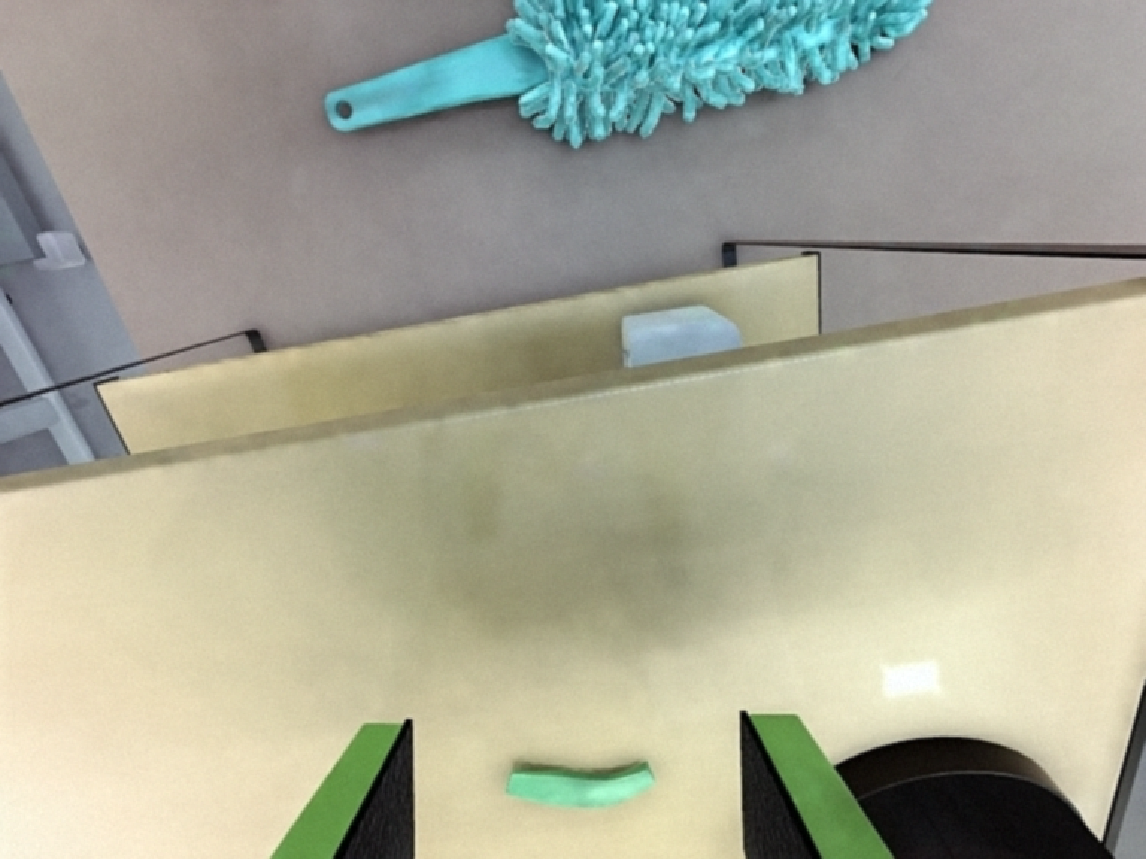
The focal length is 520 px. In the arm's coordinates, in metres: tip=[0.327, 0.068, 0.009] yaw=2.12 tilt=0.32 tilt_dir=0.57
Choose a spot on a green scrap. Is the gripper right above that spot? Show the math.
Green scrap: pixel (545, 789)
Where the gripper would land: (573, 609)
Gap right in the picture ≈ -0.007 m
Gap up in the picture ≈ -0.054 m
Picture right, in the arm's axes = (cos(yaw), sin(yaw)) = (cos(2.12), sin(2.12)) = (-0.522, 0.853)
Picture up, in the arm's axes = (-sin(yaw), cos(yaw)) = (-0.853, -0.522)
Move = gap right × picture right + gap up × picture up = -0.007 × (-0.522, 0.853) + (-0.054) × (-0.853, -0.522) = (0.050, 0.022) m
Target = tip + move = (0.327, 0.068) + (0.050, 0.022) = (0.377, 0.090) m
Length of the move = √(0.050² + 0.022²) = 0.055 m
Lined up (within 0.02 m)? 0.055 ≥ 0.02, so no
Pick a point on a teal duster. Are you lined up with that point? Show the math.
Teal duster: pixel (627, 49)
Where the gripper would land: (573, 609)
Gap right in the picture ≈ 0.037 m
Gap up in the picture ≈ 0.189 m
Picture right, in the arm's axes = (cos(yaw), sin(yaw)) = (cos(2.12), sin(2.12)) = (-0.522, 0.853)
Picture up, in the arm's axes = (-sin(yaw), cos(yaw)) = (-0.853, -0.522)
Move = gap right × picture right + gap up × picture up = 0.037 × (-0.522, 0.853) + 0.189 × (-0.853, -0.522) = (-0.181, -0.067) m
Target = tip + move = (0.327, 0.068) + (-0.181, -0.067) = (0.146, 0.001) m
Length of the move = √((-0.181)² + (-0.067)²) = 0.193 m
Lined up (within 0.02 m)? 0.193 ≥ 0.02, so no
